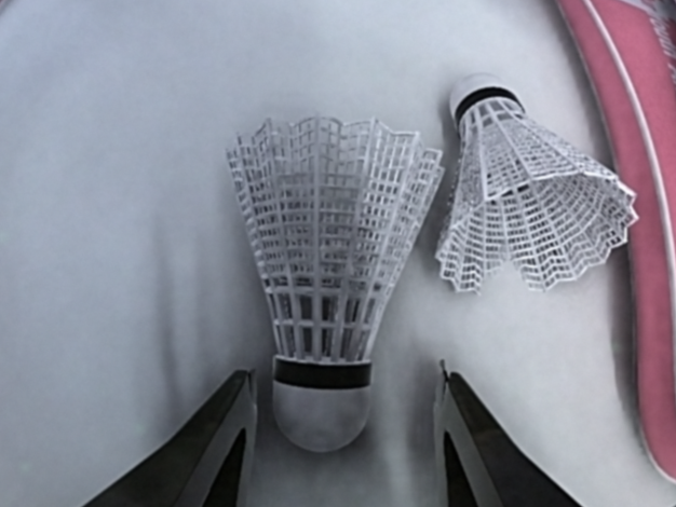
Q: How long would a straight line from the spot at pixel 319,428 to the white shuttlecock at 333,406 be?
A: It comes to 7 mm.
Q: Quick one: depth of the white shuttlecock at 333,406?
A: Around 89 mm.
Q: From where the camera stands, is the spot at pixel 476,453 or the spot at pixel 319,428 closer?
A: The closer one is the spot at pixel 476,453.
Q: How far away does the spot at pixel 524,433 sit from the point where this was shot?
A: It's 108 mm away.
Q: Tell me the distance from the viewpoint to the spot at pixel 668,377.
A: That's 87 mm.
Q: Compute the depth of the spot at pixel 614,488 in camera coordinates.
A: Its depth is about 97 mm.
Q: How far into the scene is the spot at pixel 161,414, counting from the camera?
A: The spot at pixel 161,414 sits about 112 mm away.
